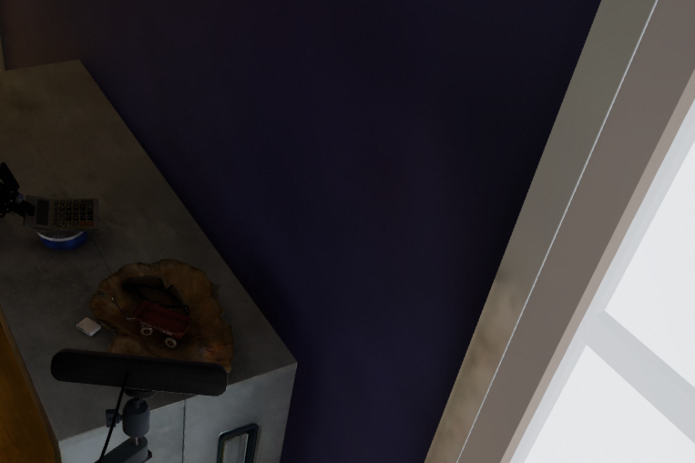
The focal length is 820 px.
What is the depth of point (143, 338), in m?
1.471
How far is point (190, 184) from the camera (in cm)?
178.2
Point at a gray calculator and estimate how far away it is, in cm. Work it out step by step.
Position in the image: (54, 216)
Edge pixels: (23, 212), (98, 216)
Apparent size = sqrt((98 - 23)^2 + (216 - 212)^2) = 75 px
Real size ≈ 14.5 cm
Depth = focal length * real size / apparent size = 820 * 14.5 / 75 = 158.5 cm
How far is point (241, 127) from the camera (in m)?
1.488
